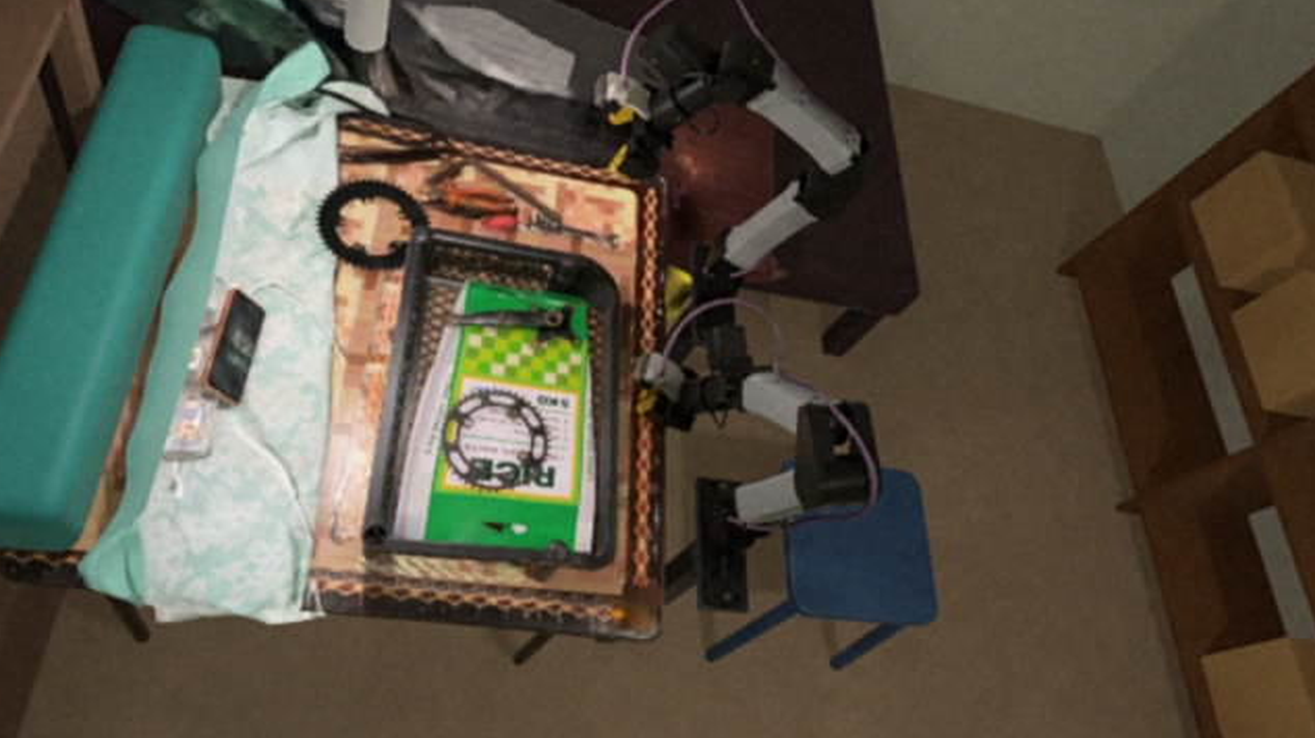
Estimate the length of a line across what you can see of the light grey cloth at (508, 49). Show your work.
Actual size ≈ 32.7 cm
Edge pixels: (421, 20), (571, 70)
Size in the image = √((571 − 421)² + (70 − 20)²) = 158 px
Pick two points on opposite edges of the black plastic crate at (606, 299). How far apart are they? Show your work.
Actual size ≈ 35.6 cm
Edge pixels: (384, 392), (617, 420)
Size in the image = √((617 − 384)² + (420 − 392)²) = 235 px
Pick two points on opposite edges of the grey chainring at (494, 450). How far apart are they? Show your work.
Actual size ≈ 16.6 cm
Edge pixels: (494, 388), (494, 491)
Size in the image = 491 − 388 = 103 px
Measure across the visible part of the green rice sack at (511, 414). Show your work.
Actual size ≈ 27.1 cm
Edge pixels: (419, 406), (593, 422)
Size in the image = √((593 − 419)² + (422 − 406)²) = 175 px
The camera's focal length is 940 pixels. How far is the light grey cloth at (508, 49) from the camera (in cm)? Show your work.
Distance from the camera = focal length × actual size / size in the image = 940 × 32.7 / 158 = 194.5 cm
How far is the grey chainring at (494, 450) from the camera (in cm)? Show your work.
Distance from the camera = focal length × actual size / size in the image = 940 × 16.6 / 103 = 151.5 cm
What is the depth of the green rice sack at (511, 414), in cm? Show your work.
Distance from the camera = focal length × actual size / size in the image = 940 × 27.1 / 175 = 145.6 cm
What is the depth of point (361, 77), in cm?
195.4
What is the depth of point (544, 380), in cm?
152.2
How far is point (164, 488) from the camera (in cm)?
125.0
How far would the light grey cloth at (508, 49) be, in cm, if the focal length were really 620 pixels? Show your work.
Distance from the camera = focal length × actual size / size in the image = 620 × 32.7 / 158 = 128.3 cm
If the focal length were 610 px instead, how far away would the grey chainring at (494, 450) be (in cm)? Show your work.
Distance from the camera = focal length × actual size / size in the image = 610 × 16.6 / 103 = 98.3 cm
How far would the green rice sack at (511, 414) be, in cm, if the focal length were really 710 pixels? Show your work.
Distance from the camera = focal length × actual size / size in the image = 710 × 27.1 / 175 = 109.9 cm
